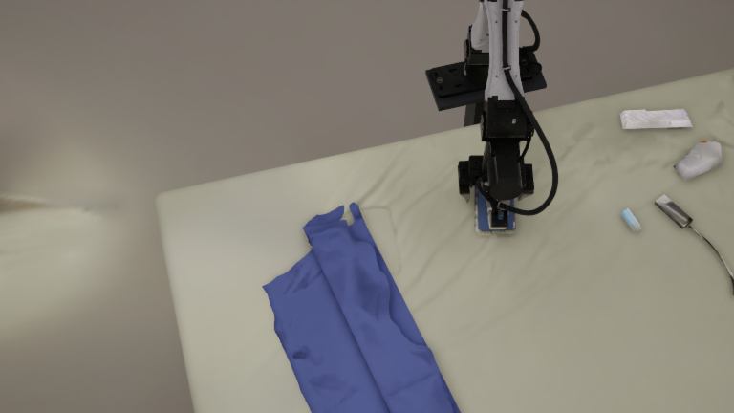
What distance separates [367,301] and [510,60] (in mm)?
502

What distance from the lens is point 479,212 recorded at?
2.480 m

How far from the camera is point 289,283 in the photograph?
2406 mm

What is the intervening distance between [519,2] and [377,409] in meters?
0.733

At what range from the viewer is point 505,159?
2271 mm

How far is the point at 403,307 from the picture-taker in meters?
2.382

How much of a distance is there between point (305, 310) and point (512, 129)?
0.495 metres

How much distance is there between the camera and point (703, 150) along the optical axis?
99.79 inches

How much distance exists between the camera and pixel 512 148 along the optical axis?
7.488ft

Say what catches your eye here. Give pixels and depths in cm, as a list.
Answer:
- white packet (694, 160): 252.3 cm
- flat white bar (641, 116): 258.3 cm
- blue short sleeved shirt (385, 359): 232.0 cm

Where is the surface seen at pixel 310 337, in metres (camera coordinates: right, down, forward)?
(-0.101, 0.233, 2.351)

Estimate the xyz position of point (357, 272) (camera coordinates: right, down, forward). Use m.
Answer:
(-0.016, 0.121, 2.407)

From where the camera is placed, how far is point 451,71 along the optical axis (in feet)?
8.682

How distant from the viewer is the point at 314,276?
94.99 inches

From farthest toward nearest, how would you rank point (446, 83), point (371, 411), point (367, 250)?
1. point (446, 83)
2. point (367, 250)
3. point (371, 411)

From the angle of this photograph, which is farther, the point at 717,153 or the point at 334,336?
the point at 717,153

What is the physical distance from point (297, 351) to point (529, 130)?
56.1 centimetres

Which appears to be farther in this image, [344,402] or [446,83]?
[446,83]
